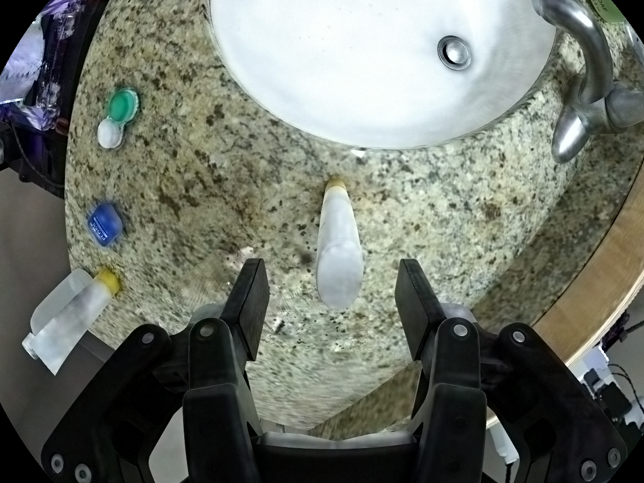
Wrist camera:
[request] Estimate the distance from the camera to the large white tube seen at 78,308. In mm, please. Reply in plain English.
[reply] 198mm.
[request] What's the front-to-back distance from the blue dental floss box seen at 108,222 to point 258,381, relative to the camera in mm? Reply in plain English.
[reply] By about 147mm.
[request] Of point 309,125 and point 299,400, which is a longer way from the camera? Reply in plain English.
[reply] Probably point 299,400.
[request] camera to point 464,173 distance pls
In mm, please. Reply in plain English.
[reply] Estimated at 197mm.
